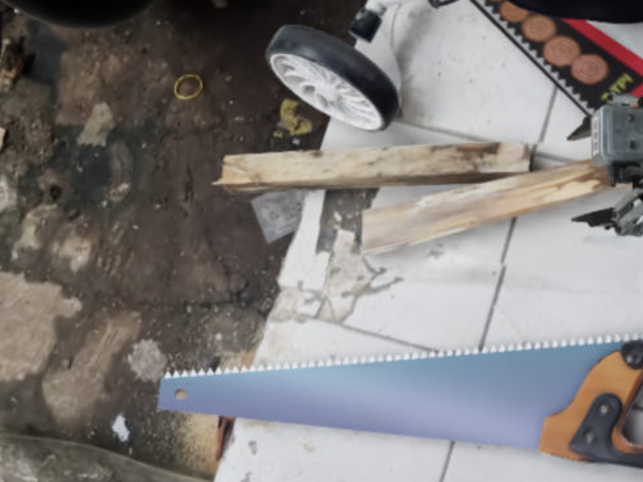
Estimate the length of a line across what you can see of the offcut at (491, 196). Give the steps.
Real size ≈ 3.6 cm
Edge pixels: (488, 181), (497, 220)
Apparent size = √((497 − 488)² + (220 − 181)²) = 40 px
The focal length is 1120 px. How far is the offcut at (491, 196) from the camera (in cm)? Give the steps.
Distance from the camera = focal length × real size ÷ apparent size = 1120 × 3.6 ÷ 40 = 100.8 cm
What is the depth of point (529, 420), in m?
0.978
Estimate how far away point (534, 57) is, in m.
1.054
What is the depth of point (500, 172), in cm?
101.2
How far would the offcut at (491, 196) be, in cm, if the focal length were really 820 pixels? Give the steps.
Distance from the camera = focal length × real size ÷ apparent size = 820 × 3.6 ÷ 40 = 73.8 cm
